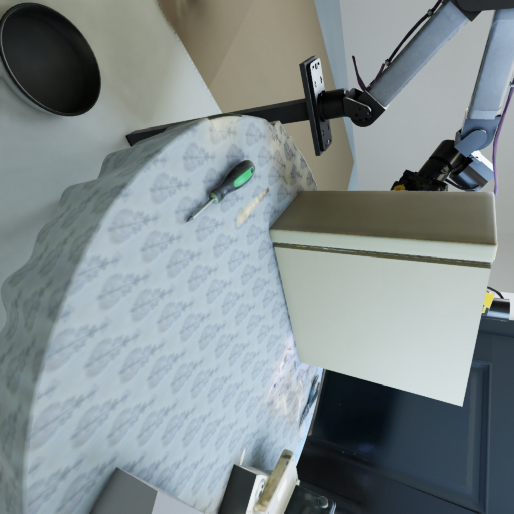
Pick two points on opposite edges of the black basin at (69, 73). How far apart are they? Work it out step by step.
Actual span ≈ 26.7 cm
Opposite edges: (50, 7), (50, 114)
Span in pixels = 114 − 7 = 107 px
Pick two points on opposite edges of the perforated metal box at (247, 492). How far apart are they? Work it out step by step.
Actual span ≈ 6.1 cm
Opposite edges: (226, 486), (259, 496)
Span in pixels = √((259 − 226)² + (496 − 486)²) = 34 px
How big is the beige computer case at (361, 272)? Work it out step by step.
Actual span ≈ 35.3 cm
Opposite edges: (276, 254), (484, 300)
Span in pixels = √((484 − 276)² + (300 − 254)²) = 213 px
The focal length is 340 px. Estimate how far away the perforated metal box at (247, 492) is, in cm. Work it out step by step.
Distance = focal length × actual span / span in pixels = 340 × 6.1 / 34 = 61.0 cm
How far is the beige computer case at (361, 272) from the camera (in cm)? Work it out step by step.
Distance = focal length × actual span / span in pixels = 340 × 35.3 / 213 = 56.3 cm
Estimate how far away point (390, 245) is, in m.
0.544
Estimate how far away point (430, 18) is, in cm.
61.5
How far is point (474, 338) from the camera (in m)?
0.572
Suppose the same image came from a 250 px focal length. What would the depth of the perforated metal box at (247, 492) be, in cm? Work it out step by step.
Distance = focal length × actual span / span in pixels = 250 × 6.1 / 34 = 44.9 cm
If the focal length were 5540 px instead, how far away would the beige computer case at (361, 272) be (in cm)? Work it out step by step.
Distance = focal length × actual span / span in pixels = 5540 × 35.3 / 213 = 918.1 cm
